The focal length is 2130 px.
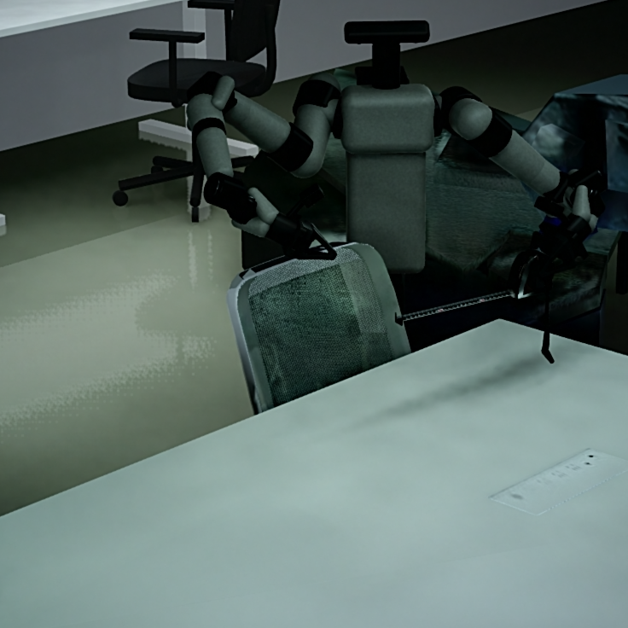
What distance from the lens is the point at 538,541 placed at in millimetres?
3600

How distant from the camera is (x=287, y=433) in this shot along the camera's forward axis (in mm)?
4051

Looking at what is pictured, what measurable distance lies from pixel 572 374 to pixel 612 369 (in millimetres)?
86

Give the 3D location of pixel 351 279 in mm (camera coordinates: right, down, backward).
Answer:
(77, -72, -4443)

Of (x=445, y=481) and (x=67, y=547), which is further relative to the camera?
(x=445, y=481)

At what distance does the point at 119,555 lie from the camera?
3559 millimetres

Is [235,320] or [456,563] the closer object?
[456,563]

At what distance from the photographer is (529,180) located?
452.2 cm

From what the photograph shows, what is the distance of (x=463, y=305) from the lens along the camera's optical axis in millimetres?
4088

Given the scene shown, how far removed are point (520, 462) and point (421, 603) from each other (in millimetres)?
595

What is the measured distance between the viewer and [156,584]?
3458 mm

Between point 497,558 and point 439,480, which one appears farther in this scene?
point 439,480

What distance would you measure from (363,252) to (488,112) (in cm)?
39.4

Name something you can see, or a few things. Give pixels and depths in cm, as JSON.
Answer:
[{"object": "black rounded gadget", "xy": [531, 263], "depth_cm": 412.1}]

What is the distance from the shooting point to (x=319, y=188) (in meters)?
4.094

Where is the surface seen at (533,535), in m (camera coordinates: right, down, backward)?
(0.374, 0.377, -3.622)

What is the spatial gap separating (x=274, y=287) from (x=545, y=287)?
0.543 m

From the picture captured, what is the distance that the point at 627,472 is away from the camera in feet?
12.687
